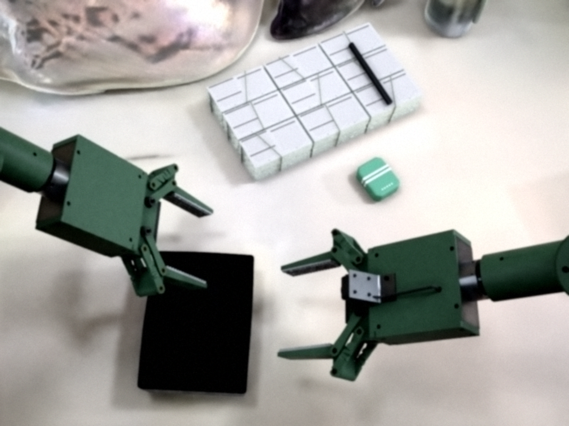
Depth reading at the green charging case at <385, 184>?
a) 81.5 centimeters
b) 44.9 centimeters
a
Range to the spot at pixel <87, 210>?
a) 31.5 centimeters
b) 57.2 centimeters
b
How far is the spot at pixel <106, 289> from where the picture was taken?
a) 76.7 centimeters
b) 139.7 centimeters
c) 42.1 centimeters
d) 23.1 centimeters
a
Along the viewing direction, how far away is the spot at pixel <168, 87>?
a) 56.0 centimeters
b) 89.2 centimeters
b
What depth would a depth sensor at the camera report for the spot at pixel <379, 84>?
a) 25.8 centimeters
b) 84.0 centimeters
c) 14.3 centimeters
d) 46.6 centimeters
b
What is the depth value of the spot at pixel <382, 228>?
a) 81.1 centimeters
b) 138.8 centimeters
a
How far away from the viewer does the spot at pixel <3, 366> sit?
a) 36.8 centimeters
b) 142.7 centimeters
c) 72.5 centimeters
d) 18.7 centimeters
c
